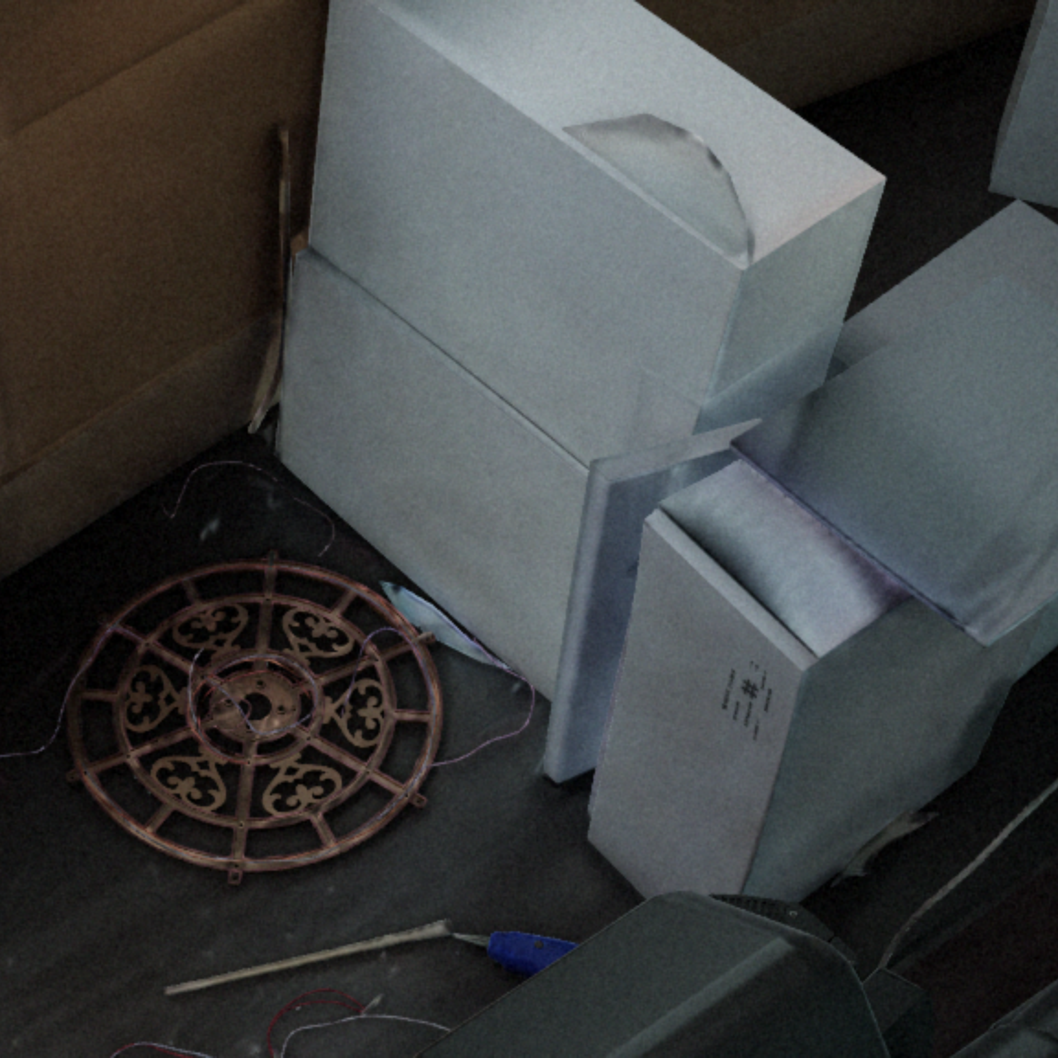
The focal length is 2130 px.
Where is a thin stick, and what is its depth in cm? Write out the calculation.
Pixel: (289, 963)
Endpoints: (161, 989), (453, 925)
Apparent size = sqrt((453 - 161)^2 + (989 - 925)^2) = 299 px
Physical size ≈ 19.4 cm
Distance from the camera = focal length * physical size / apparent size = 2130 * 19.4 / 299 = 138.2 cm
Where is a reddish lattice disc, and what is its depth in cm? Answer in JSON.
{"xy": [281, 724], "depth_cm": 149.6}
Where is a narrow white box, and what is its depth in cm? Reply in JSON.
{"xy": [794, 689], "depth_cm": 114.4}
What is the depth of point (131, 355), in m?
1.437
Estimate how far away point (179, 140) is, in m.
1.324
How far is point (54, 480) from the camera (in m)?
1.484
